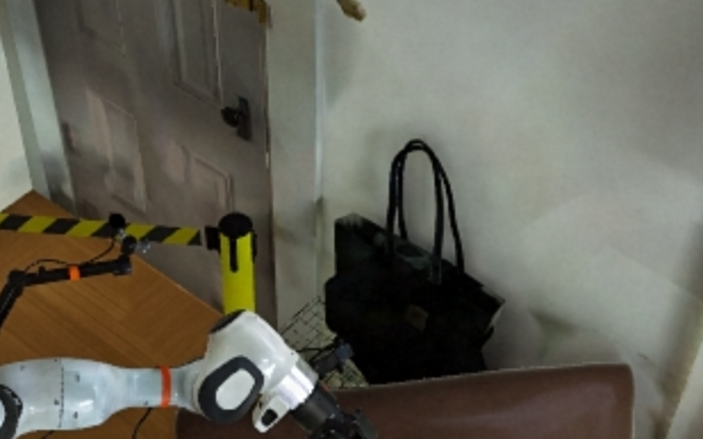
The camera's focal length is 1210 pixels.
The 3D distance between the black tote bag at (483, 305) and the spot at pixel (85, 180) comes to 5.0 ft.
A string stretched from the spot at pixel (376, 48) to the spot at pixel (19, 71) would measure 4.8 ft.
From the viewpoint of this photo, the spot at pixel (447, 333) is 8.5 ft away.
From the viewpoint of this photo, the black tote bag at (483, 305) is 8.4 ft away.
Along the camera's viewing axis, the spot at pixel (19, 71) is 11.3 ft out.
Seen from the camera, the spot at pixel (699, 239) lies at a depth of 7.0 ft.
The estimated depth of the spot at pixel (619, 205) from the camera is 7.3 ft.
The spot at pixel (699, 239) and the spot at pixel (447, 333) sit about 2.1 ft from each other.
